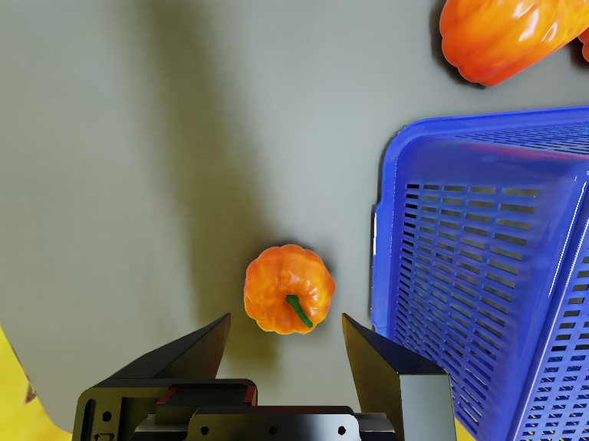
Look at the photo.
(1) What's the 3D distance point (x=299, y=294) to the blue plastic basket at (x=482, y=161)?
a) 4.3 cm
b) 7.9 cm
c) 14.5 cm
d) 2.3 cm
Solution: c
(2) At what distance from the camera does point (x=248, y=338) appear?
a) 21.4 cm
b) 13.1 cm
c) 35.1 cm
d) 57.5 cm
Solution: a
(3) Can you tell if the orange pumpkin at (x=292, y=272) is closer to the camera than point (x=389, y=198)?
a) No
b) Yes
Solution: b
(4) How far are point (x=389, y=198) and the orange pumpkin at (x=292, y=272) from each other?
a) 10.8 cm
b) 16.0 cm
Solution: a
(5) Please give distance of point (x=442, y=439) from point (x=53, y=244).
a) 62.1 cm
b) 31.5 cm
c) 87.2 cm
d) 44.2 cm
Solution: b
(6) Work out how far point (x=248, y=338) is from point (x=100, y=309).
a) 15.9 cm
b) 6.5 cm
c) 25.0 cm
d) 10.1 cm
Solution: a
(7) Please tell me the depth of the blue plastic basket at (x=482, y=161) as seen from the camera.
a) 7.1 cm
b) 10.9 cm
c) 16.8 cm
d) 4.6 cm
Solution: b
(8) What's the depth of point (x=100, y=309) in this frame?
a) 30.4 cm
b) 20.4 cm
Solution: b
